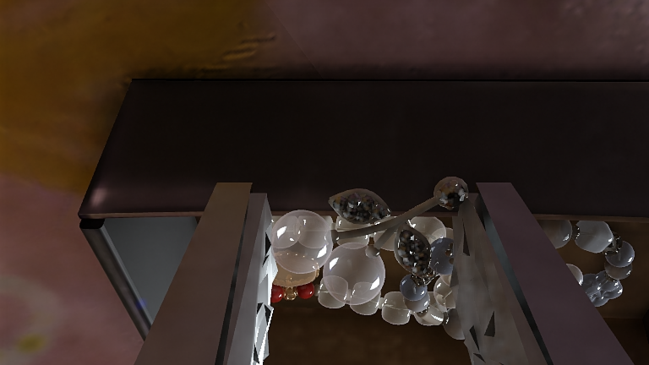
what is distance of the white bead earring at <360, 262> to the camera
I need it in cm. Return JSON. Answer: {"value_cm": 8.0}
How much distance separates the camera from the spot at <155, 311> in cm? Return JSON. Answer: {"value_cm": 15.5}
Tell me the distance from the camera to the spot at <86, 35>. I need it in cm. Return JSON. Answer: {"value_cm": 14.3}
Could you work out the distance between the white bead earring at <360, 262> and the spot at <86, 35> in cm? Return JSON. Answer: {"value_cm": 9.5}
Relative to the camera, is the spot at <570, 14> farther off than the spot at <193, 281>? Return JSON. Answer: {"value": true}
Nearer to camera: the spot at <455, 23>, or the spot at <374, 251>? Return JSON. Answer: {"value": "spot at <374, 251>"}
